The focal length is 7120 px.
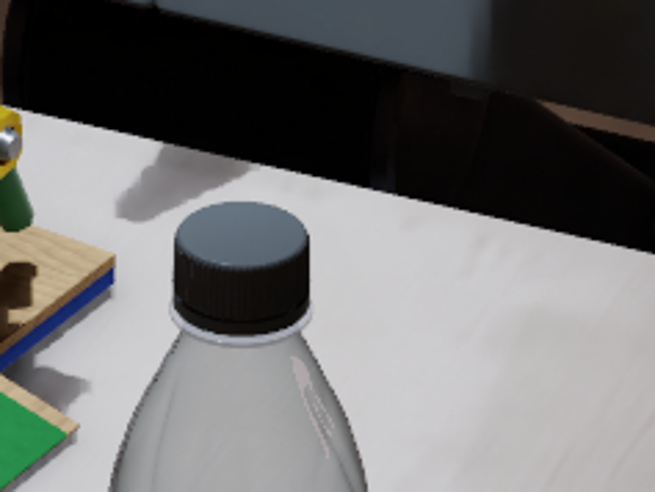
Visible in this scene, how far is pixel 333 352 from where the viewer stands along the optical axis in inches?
78.58

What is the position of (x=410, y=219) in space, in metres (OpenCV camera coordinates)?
(0.024, -0.008, 2.058)

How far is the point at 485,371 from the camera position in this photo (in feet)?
6.525

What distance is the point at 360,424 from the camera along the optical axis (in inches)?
77.34

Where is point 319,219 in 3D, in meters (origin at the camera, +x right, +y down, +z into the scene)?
(-0.002, -0.008, 2.057)

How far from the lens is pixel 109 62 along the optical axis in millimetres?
2377

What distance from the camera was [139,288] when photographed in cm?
202.3

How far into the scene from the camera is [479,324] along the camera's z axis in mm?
2010

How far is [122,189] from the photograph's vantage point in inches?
81.49

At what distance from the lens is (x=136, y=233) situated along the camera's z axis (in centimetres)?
204.9

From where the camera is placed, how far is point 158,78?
237.1 centimetres
